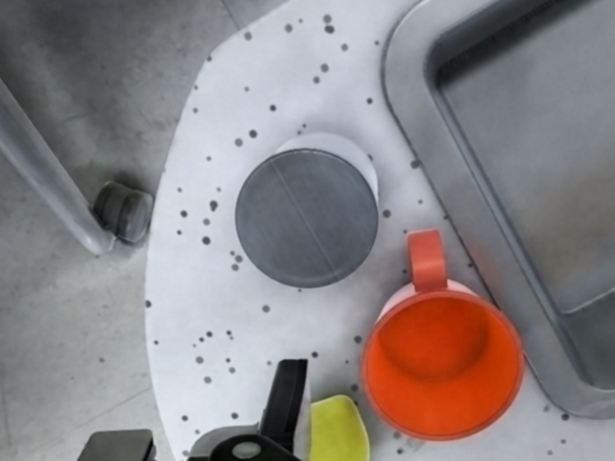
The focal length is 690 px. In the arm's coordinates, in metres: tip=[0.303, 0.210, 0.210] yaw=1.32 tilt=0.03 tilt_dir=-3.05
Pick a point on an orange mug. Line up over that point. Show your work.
Orange mug: pixel (460, 346)
Going straight down, the gripper lands at: (443, 259)
Gap right in the picture: about 0.007 m
Gap up in the picture: about -0.036 m
Picture right, in the arm's axes = (cos(yaw), sin(yaw)) = (cos(1.32), sin(1.32)) = (0.248, 0.969)
Picture up, in the arm's axes = (-sin(yaw), cos(yaw)) = (-0.969, 0.248)
Move = gap right * picture right + gap up * picture up = 0.007 * (0.248, 0.969) + (-0.036) * (-0.969, 0.248) = (0.037, -0.002) m
New position = tip + move = (0.303, 0.210) + (0.037, -0.002) = (0.340, 0.208) m
Length of the move = sqrt(0.037^2 + (-0.002)^2) = 0.037 m
Already lined up (within 0.02 m)? 0.037 >= 0.02, so no
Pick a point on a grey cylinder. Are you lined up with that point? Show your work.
Grey cylinder: pixel (313, 232)
Going straight down, the gripper lands at: (443, 259)
Gap right in the picture: about -0.046 m
Gap up in the picture: about 0.024 m
Picture right, in the arm's axes = (cos(yaw), sin(yaw)) = (cos(1.32), sin(1.32)) = (0.248, 0.969)
Picture up, in the arm's axes = (-sin(yaw), cos(yaw)) = (-0.969, 0.248)
Move = gap right * picture right + gap up * picture up = -0.046 * (0.248, 0.969) + 0.024 * (-0.969, 0.248) = (-0.035, -0.039) m
New position = tip + move = (0.303, 0.210) + (-0.035, -0.039) = (0.268, 0.171) m
Length of the move = sqrt((-0.035)^2 + (-0.039)^2) = 0.052 m
Lined up (within 0.02 m)? 0.052 >= 0.02, so no
